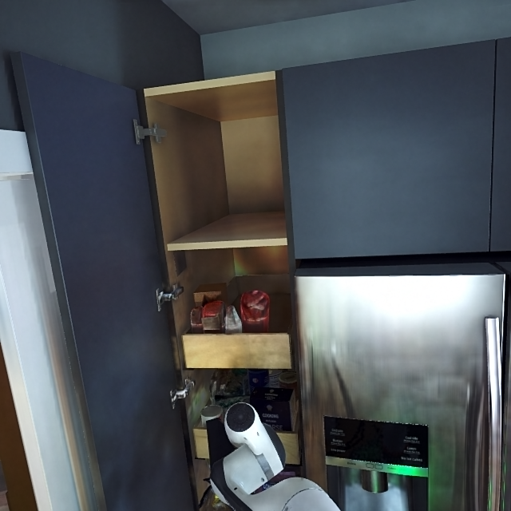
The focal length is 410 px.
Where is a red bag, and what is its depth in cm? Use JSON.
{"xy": [259, 310], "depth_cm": 123.4}
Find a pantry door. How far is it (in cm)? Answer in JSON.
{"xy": [139, 427], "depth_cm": 102.0}
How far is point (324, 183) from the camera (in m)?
1.011
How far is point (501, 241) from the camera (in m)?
0.961
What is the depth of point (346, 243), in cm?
103.3
